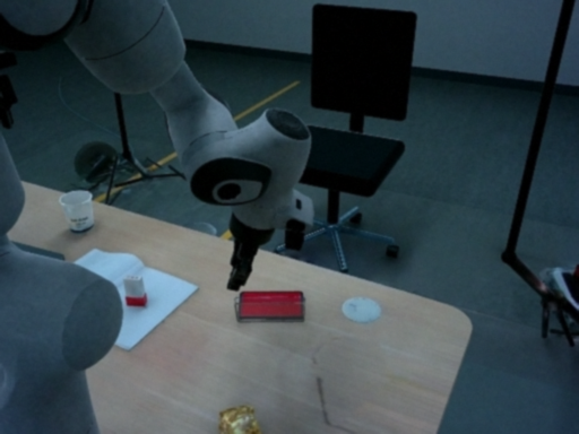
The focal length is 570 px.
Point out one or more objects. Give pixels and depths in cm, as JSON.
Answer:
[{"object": "white paper cup", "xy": [76, 211], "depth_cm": 133.9}, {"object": "office chair", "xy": [370, 50], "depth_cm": 229.2}, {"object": "rectangular stamp", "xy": [138, 288], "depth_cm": 111.3}]

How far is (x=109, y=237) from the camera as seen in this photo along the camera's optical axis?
1.358 meters

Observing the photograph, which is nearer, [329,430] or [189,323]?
[329,430]

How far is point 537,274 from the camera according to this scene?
2.409 meters

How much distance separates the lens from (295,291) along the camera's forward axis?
1170mm

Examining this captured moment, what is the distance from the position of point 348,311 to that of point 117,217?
66.2 cm

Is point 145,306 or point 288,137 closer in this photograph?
point 288,137

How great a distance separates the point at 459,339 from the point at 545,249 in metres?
1.732

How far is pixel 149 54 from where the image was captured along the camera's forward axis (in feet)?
1.887

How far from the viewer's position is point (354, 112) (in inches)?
96.43

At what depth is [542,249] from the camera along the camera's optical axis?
8.434 ft

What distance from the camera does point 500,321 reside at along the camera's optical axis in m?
2.150

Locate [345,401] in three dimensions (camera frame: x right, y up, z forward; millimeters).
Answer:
(91, -301, 931)

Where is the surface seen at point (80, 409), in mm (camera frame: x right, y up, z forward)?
(-245, -227, 672)

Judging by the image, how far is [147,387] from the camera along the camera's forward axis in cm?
95.9

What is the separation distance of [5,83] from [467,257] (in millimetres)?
1998

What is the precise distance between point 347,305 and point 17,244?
0.766m

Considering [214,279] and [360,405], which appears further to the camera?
[214,279]
